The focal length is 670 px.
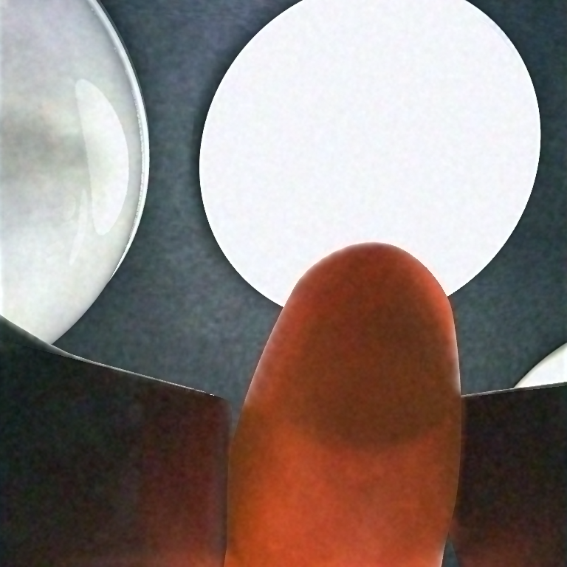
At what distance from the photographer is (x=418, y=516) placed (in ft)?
0.244

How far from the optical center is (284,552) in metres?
0.076

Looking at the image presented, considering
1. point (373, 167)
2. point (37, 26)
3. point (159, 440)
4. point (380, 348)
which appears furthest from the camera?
point (373, 167)

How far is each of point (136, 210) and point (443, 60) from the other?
9.3 cm

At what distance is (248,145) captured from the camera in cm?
18.6

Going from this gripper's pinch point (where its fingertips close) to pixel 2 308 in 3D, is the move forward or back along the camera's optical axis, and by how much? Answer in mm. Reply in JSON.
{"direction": "forward", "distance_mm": 44}

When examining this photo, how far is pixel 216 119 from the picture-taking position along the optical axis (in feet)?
0.583

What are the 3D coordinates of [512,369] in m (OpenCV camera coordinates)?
(0.082, 0.031, 0.240)

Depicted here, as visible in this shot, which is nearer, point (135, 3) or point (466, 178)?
point (135, 3)

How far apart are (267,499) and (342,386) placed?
0.055ft

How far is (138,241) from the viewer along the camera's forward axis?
0.655 feet

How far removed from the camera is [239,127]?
182mm

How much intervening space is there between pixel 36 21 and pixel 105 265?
56 millimetres

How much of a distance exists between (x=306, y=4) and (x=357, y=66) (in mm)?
24

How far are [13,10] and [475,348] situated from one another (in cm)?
17.5

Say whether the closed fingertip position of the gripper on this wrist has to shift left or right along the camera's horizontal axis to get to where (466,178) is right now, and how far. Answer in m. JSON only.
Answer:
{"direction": "right", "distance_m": 0.049}

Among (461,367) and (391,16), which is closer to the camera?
(391,16)

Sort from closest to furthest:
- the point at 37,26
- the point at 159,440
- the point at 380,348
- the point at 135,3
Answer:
the point at 159,440 → the point at 380,348 → the point at 37,26 → the point at 135,3

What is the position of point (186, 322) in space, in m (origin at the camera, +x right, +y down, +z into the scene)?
(-0.031, 0.012, 0.213)

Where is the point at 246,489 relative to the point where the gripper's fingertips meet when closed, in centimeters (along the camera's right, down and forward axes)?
(-1.0, 0.4, -1.5)

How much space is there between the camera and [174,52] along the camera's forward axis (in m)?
0.179

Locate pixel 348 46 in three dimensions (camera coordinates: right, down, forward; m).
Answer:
(0.017, -0.063, 0.179)

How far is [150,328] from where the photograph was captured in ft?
0.697

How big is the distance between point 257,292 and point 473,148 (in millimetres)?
78

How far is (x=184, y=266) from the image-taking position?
205 millimetres

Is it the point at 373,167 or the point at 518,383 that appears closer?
the point at 373,167

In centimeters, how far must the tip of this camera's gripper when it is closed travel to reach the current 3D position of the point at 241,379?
13.4
